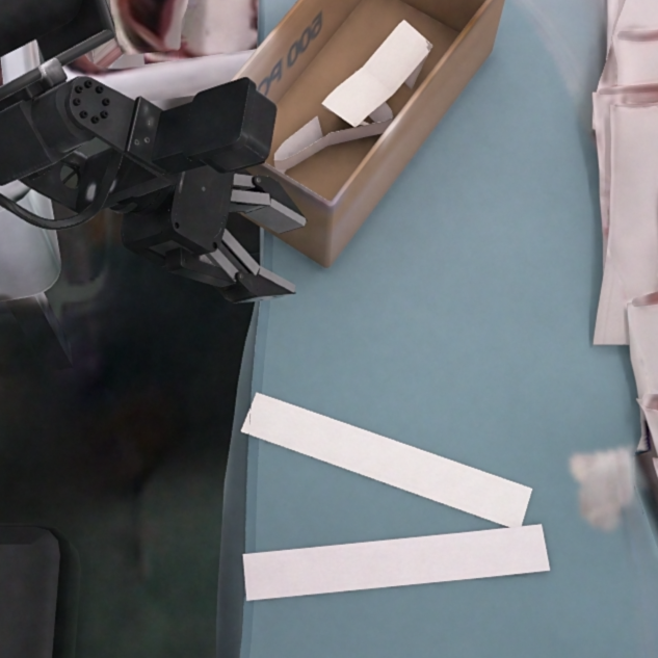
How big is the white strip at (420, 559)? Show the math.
True span ≈ 23.1 cm
Endpoints: (245, 577), (545, 547)
Span in the image = sqrt((545 - 245)^2 + (577 - 547)^2) = 301 px
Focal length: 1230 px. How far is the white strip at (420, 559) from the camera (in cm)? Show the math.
Distance from the camera = focal length * true span / span in the image = 1230 * 23.1 / 301 = 94.4 cm
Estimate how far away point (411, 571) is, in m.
0.942
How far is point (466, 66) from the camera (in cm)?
107.2
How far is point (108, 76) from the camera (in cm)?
134.6
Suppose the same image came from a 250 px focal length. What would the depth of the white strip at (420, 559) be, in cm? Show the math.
Distance from the camera = focal length * true span / span in the image = 250 * 23.1 / 301 = 19.2 cm
